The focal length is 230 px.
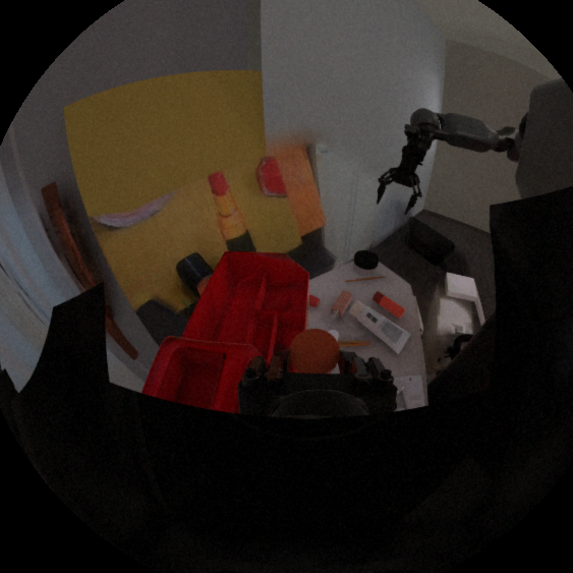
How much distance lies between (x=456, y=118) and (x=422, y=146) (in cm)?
16.8

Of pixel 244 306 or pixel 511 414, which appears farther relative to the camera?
pixel 244 306

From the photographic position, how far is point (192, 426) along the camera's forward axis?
0.015m

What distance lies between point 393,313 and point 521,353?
24.99 inches

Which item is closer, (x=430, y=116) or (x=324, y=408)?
(x=324, y=408)

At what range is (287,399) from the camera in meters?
0.092

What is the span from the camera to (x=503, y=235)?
1.3 centimetres

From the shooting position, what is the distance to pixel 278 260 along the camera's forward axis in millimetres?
441

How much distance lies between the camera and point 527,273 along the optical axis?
0.012 m

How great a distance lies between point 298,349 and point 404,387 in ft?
1.208

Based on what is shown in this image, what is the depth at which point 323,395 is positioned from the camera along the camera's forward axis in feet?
0.282

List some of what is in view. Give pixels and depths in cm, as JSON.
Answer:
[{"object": "large white tube", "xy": [393, 334], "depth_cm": 52.2}]

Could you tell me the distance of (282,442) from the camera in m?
0.014

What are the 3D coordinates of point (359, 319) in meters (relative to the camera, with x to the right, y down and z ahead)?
(0.188, 0.085, 0.559)

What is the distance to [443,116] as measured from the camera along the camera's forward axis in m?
0.415

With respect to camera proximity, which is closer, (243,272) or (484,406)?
(484,406)

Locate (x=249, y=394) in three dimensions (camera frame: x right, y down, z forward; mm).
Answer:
(-20, 57, 110)

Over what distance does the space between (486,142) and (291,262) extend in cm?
67.5
